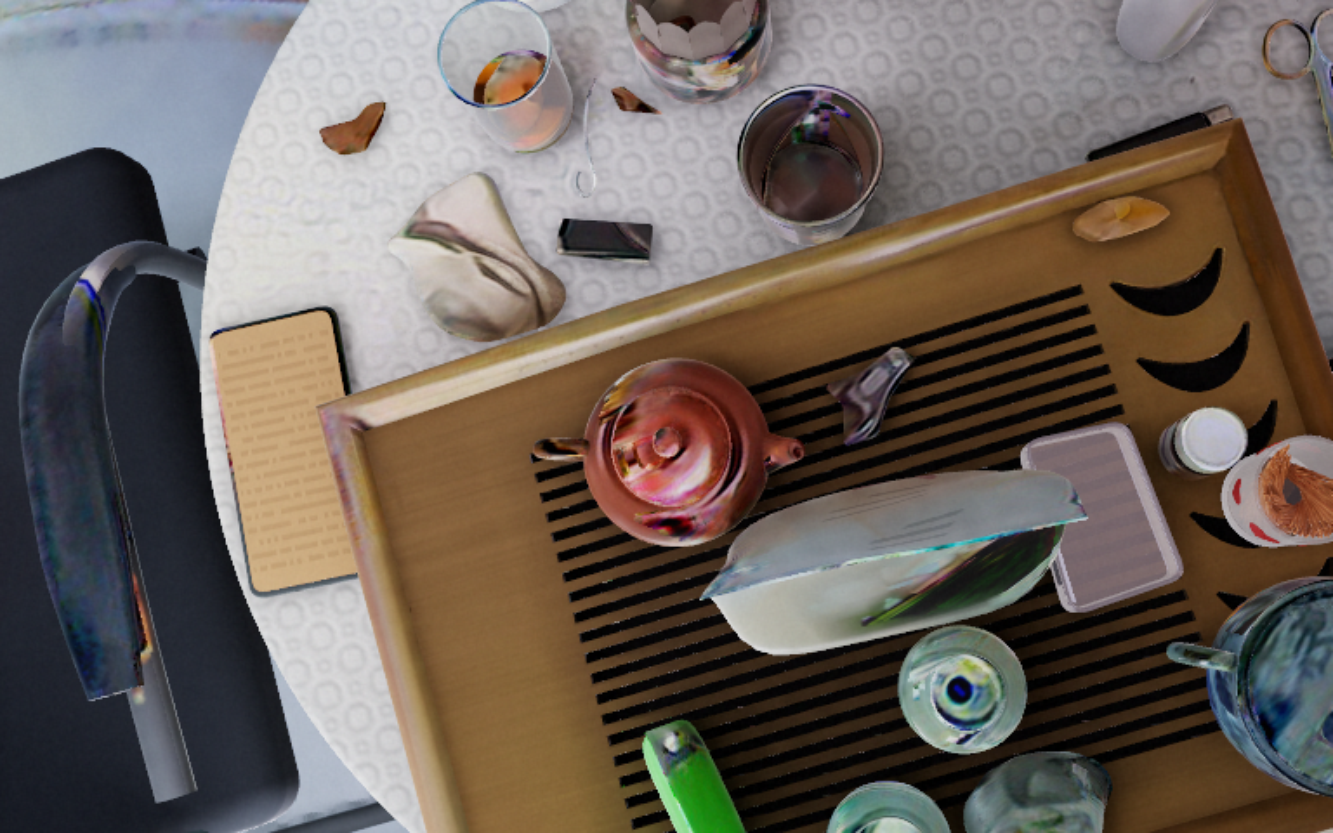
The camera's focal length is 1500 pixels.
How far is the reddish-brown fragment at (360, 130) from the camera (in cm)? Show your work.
True size ≈ 3.4 cm
Edges: (327, 147), (381, 120)
Size in the image = √((381 − 327)² + (147 − 120)²) = 60 px
Depth = focal length × true size / size in the image = 1500 × 3.4 / 60 = 85.0 cm
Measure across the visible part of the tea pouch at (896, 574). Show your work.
True size ≈ 6.4 cm
Edges: (877, 484), (909, 631)
Size in the image = √((909 − 877)² + (631 − 484)²) = 150 px
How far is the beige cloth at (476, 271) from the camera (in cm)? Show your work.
True size ≈ 9.3 cm
Edges: (427, 198), (519, 334)
Size in the image = √((519 − 427)² + (334 − 198)²) = 164 px
Depth = focal length × true size / size in the image = 1500 × 9.3 / 164 = 85.1 cm
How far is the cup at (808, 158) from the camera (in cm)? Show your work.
True size ≈ 8.0 cm
Edges: (773, 230), (843, 90)
Size in the image = √((843 − 773)² + (230 − 90)²) = 157 px
Depth = focal length × true size / size in the image = 1500 × 8.0 / 157 = 76.4 cm
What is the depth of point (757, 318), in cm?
73.6
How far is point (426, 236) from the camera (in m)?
0.82
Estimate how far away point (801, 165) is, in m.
0.80
